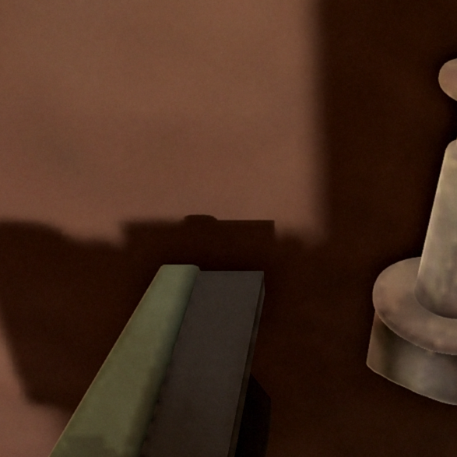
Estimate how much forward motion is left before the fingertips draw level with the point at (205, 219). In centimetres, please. Along the gripper's pointing direction, the point at (205, 219) lies ahead of the fingertips by 1.6 centimetres.
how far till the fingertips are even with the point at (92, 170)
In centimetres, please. The along-axis distance from the fingertips to the point at (92, 170) works out to 1.5 centimetres.
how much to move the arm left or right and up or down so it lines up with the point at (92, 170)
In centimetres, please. In the wrist camera view, aligning the jaws with the point at (92, 170) takes a move of 4.4 centimetres to the left and 1.7 centimetres up.
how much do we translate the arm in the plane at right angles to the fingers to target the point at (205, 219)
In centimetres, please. The end effector points straight at the point at (205, 219) after shifting 3.0 centimetres to the left and 0.9 centimetres up.
